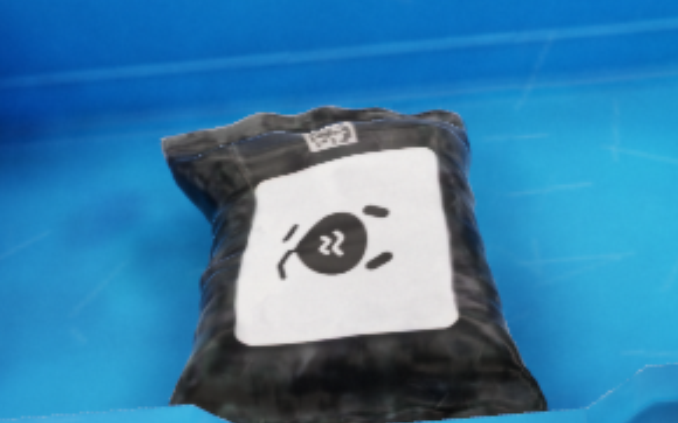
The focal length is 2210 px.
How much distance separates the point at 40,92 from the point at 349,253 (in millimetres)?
138

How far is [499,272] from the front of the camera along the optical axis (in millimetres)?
580

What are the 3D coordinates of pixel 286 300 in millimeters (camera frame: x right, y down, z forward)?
(-13, 22, 536)

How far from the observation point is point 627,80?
0.639 m

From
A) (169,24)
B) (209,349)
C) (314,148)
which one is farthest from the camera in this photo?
(169,24)

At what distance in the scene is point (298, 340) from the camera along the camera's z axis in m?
0.527

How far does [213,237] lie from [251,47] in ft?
0.272

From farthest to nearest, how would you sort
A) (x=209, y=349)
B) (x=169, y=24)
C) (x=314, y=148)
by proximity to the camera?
(x=169, y=24) > (x=314, y=148) > (x=209, y=349)

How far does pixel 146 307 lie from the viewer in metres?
0.583

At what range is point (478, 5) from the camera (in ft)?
2.070

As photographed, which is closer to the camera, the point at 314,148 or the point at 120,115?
the point at 314,148

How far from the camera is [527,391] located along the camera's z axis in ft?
1.719

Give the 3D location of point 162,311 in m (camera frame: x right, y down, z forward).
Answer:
(-0.046, 0.026, 0.581)

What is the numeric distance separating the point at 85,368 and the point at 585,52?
176 millimetres

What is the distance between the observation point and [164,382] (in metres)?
0.560

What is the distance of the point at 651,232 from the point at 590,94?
0.065 metres

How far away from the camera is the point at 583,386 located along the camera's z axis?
543mm

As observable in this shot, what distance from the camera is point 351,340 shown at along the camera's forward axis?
1.725 ft

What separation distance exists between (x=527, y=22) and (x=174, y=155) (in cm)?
11.1

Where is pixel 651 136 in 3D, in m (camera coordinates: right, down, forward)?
(0.088, -0.021, 0.619)

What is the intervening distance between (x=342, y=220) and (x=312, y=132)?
0.040 m

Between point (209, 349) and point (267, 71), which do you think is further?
point (267, 71)

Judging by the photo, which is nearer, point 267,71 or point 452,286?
point 452,286
